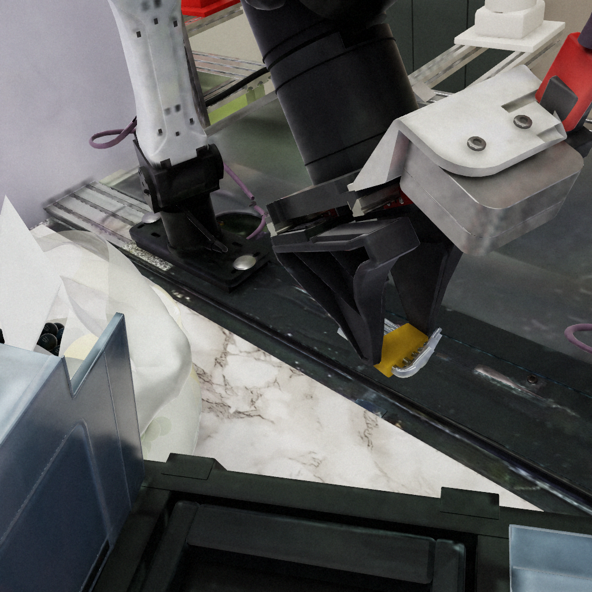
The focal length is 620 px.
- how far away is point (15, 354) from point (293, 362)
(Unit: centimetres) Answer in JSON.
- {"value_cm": 46.8}
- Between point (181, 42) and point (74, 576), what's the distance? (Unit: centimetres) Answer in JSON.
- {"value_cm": 45.9}
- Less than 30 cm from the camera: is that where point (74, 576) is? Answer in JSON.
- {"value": true}
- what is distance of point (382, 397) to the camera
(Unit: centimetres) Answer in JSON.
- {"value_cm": 57.7}
